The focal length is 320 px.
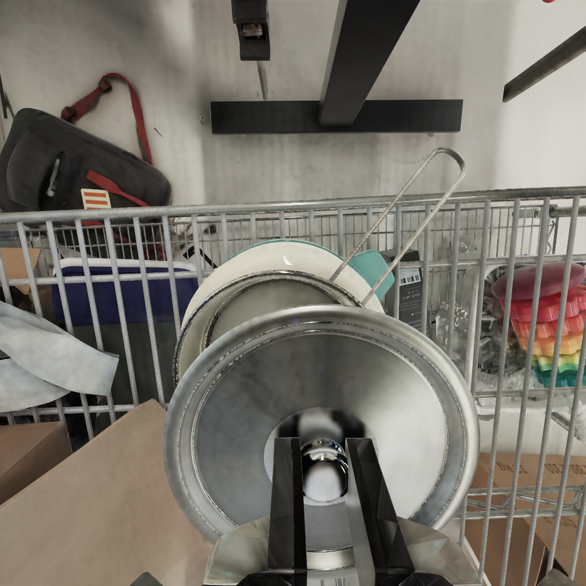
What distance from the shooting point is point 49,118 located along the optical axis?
2.556 ft

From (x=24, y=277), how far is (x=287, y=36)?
82.7cm

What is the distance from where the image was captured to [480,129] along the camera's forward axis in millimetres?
864

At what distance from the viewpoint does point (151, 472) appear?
0.231m

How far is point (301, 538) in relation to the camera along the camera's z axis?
6.4 cm

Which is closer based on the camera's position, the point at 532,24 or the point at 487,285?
the point at 487,285

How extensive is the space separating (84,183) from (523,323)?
3.436 ft

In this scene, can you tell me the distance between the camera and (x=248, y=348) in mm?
95

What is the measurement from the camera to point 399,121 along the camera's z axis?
2.588ft

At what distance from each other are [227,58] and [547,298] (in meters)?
0.928

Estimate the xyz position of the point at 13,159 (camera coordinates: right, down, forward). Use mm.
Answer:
(-661, -316, 756)

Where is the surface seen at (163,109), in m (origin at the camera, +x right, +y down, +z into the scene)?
(-0.345, -0.488, 0.851)

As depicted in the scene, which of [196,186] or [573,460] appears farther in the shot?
[573,460]

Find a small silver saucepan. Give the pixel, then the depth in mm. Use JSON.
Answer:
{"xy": [224, 313], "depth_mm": 169}

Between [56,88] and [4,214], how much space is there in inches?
35.41

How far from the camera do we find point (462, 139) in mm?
869

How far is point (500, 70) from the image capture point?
0.834 metres

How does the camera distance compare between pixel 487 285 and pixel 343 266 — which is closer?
pixel 343 266
